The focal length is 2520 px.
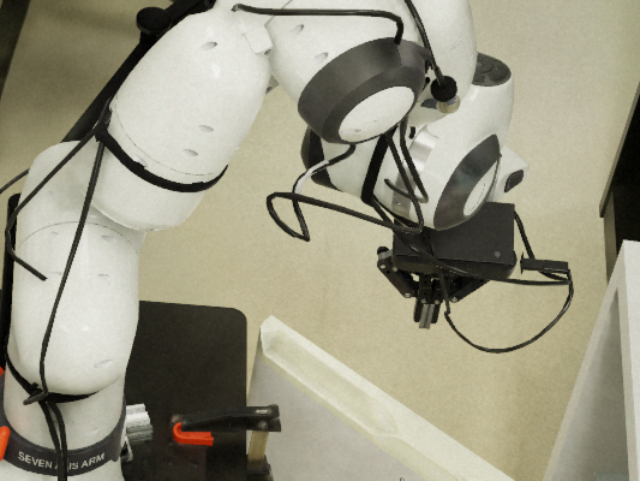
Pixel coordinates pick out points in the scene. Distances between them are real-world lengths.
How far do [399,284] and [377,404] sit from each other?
0.429ft

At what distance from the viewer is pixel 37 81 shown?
4.13 metres

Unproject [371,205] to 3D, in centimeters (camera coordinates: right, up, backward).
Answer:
(5.0, 3.4, -242.7)

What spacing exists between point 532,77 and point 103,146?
2.30 meters

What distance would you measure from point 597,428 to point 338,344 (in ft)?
2.73

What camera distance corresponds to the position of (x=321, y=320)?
386.0cm

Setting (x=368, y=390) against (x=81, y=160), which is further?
(x=368, y=390)

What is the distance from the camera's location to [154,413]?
259.6 centimetres

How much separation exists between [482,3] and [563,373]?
84.0cm

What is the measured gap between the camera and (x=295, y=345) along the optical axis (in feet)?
8.85

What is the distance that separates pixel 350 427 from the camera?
2.67 m

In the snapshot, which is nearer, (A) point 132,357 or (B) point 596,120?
(A) point 132,357

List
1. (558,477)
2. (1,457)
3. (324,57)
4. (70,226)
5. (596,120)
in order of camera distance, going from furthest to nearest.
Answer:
(596,120)
(558,477)
(1,457)
(70,226)
(324,57)

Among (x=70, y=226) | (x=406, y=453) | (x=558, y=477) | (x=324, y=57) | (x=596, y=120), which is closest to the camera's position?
(x=324, y=57)

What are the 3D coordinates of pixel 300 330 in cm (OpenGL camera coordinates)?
(-2.9, -13.6, -384.1)

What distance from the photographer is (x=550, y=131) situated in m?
4.22

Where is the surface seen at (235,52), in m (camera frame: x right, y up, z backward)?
(-0.067, 0.151, -2.025)

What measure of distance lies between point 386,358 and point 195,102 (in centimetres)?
183.5

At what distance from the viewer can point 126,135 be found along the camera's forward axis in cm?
206.5

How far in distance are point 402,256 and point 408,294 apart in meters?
0.15

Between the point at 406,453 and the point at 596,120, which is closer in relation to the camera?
the point at 406,453

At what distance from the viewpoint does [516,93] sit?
4.27 m

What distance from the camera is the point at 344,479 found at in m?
2.73
